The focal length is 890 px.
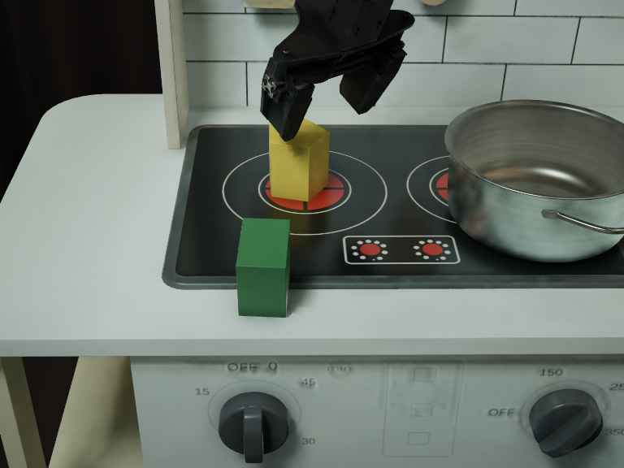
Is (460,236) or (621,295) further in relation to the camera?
(460,236)

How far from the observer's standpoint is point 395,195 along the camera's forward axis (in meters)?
0.574

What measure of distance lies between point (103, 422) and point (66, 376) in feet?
1.920

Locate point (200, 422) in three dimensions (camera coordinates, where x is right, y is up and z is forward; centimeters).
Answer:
(-6.4, -10.8, 50.9)

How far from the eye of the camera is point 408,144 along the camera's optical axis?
63.1cm

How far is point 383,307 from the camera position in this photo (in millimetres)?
486

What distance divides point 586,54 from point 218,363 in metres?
0.378

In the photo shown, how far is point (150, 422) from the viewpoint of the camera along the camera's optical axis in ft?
1.666

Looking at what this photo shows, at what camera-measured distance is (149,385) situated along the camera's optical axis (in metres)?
0.491

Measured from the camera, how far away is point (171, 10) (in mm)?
576

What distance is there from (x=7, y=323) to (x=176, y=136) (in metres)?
0.202

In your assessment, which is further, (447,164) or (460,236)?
(447,164)

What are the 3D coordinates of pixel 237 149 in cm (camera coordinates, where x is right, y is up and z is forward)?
(-5.2, 5.9, 62.0)

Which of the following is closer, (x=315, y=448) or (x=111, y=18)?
(x=315, y=448)

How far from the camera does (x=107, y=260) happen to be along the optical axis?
51.8 centimetres

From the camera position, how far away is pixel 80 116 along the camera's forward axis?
66.8 centimetres

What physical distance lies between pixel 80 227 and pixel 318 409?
183mm

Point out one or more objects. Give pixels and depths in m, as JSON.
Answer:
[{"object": "green block", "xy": [265, 262], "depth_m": 0.455}, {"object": "pot", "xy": [552, 155], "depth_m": 0.587}, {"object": "oven knob", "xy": [569, 417], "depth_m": 0.496}]
